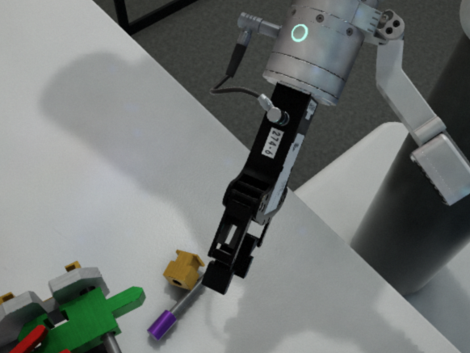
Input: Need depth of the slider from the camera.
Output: 44.3 cm
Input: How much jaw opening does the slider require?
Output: 2.9 cm
